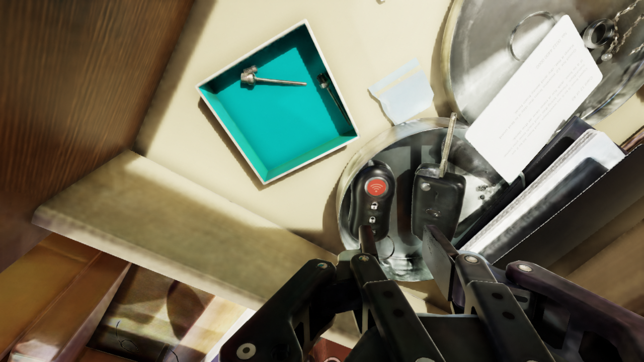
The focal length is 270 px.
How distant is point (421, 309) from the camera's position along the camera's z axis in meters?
0.25

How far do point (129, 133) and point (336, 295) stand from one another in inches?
6.23

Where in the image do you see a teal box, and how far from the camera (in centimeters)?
(305, 125), 17.9 centimeters

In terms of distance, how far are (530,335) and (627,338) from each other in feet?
0.10

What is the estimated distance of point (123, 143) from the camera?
16.9cm

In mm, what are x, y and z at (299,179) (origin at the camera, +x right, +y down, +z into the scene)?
(-17, -1, 201)

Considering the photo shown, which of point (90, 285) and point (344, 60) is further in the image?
point (90, 285)

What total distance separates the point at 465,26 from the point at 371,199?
11.6 centimetres

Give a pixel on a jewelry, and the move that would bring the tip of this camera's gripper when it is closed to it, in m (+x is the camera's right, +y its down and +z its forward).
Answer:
(605, 57), offset (0.126, -0.110, -0.002)

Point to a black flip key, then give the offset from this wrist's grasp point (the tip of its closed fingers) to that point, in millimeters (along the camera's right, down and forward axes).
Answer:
(439, 187), offset (31, -31, 9)

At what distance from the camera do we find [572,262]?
0.625 feet

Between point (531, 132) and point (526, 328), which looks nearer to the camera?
point (526, 328)

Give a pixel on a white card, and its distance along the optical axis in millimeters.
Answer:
(559,85), 165 millimeters

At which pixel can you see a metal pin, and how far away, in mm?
(245,79), 158 mm

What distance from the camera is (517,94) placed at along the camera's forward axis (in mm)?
160

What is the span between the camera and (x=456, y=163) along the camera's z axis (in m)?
0.19

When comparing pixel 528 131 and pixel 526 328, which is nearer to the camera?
pixel 526 328

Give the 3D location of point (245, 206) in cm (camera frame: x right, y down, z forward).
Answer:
(-5.9, 2.0, 21.1)

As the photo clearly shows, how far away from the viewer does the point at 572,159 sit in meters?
0.16

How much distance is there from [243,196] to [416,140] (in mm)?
132

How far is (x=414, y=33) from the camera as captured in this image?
158 millimetres

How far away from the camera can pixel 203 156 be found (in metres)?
0.19
